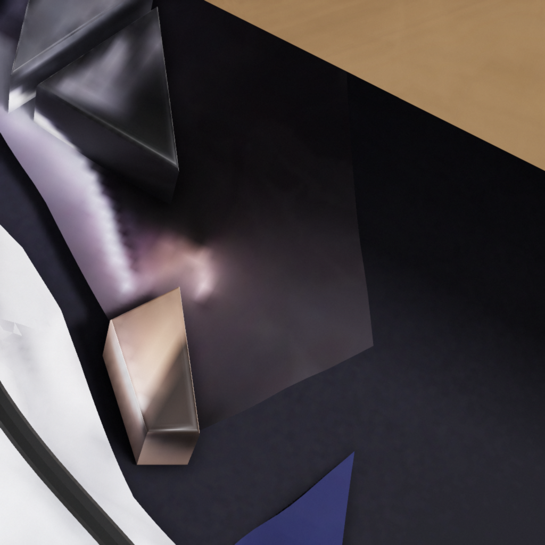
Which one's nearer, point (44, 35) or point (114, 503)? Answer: point (114, 503)
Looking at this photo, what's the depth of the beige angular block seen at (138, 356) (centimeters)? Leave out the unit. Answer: 43.9
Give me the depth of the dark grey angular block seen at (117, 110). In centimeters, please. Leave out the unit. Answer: 46.6
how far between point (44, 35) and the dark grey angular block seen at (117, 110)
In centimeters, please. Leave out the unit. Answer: 3.2
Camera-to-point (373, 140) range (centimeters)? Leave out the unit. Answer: 51.8
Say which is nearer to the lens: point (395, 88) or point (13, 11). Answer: point (395, 88)
